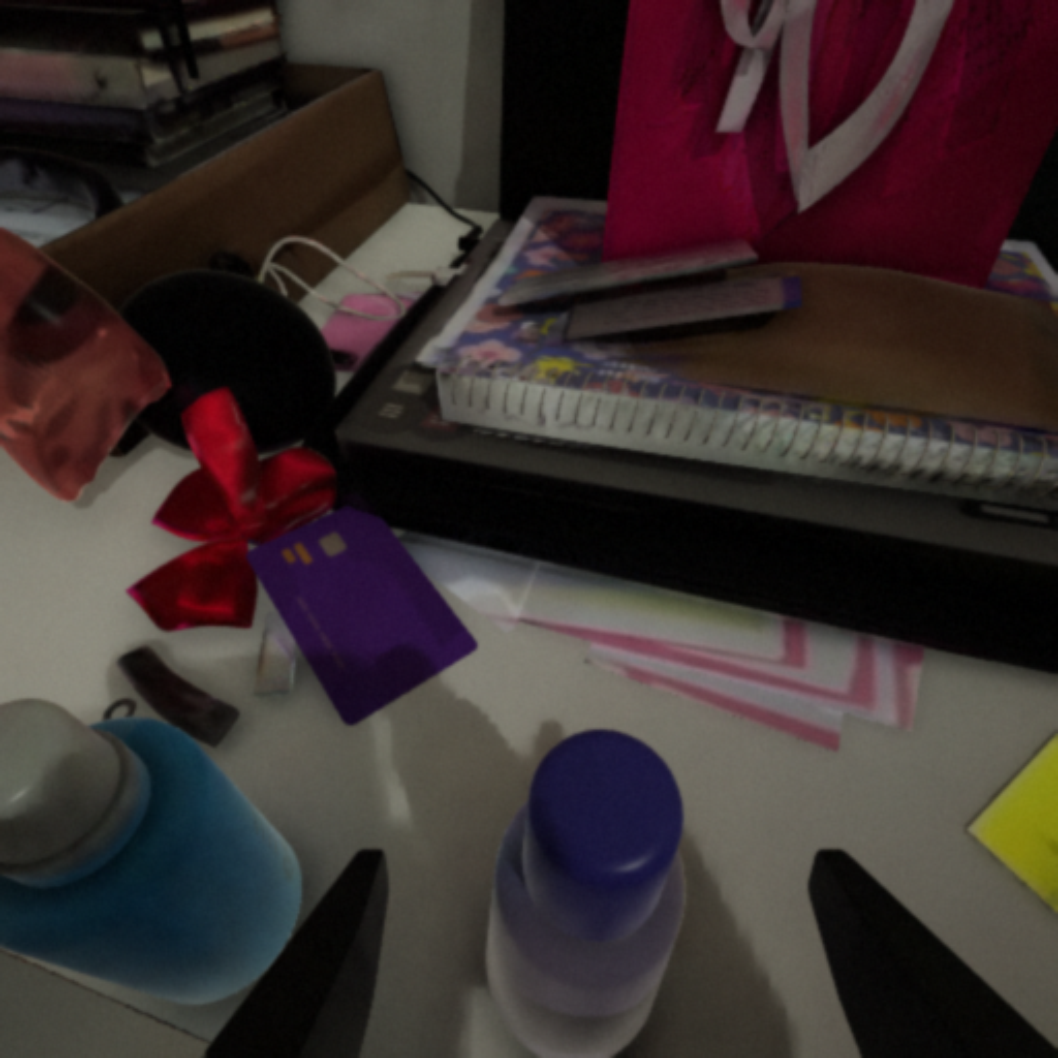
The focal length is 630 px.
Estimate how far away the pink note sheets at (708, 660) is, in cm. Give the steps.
Real span ≈ 15.7 cm
Endpoints: (473, 608), (915, 706)
Span in the image = √((915 - 473)² + (706 - 608)²) = 453 px
Depth = focal length × real span / span in the image = 630 × 15.7 / 453 = 21.8 cm
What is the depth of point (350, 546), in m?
0.255
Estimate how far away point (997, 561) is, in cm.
23.1
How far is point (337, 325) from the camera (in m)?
0.376
